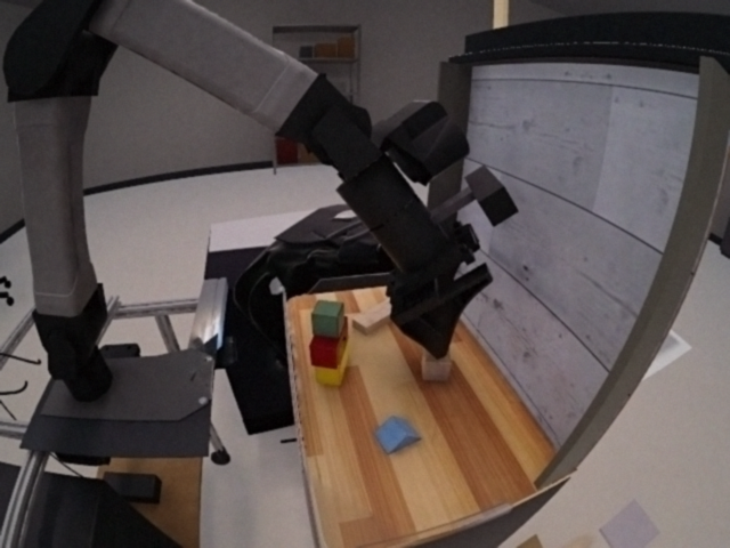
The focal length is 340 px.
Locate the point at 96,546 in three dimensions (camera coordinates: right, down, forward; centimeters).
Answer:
(-30.0, 30.4, 20.2)

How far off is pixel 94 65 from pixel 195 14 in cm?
11.2

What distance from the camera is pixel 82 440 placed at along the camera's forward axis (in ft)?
0.777

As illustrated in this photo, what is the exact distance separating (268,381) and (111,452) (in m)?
0.572

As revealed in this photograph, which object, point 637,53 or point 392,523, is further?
point 392,523

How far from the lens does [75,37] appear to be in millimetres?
132

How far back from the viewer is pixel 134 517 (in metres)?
0.304

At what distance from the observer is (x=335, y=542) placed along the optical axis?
214 mm

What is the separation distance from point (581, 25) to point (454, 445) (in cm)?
40.4

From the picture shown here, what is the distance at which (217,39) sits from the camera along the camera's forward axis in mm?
186

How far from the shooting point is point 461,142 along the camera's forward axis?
278 mm

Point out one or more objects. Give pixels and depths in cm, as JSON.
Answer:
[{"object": "blue triangular block", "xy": [391, 432], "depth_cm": 30.4}, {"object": "green block", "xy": [322, 321], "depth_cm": 34.9}, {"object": "yellow block", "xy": [322, 376], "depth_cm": 36.9}, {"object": "wooden plank", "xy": [382, 317], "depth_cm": 46.7}]

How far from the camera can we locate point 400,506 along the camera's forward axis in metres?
0.245

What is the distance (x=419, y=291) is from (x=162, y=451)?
0.296 metres

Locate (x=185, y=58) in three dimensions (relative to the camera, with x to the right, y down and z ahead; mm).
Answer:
(-129, -154, 185)

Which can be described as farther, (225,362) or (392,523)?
(225,362)

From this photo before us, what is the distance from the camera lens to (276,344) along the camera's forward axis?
0.732 m

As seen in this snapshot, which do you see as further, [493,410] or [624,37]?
[493,410]
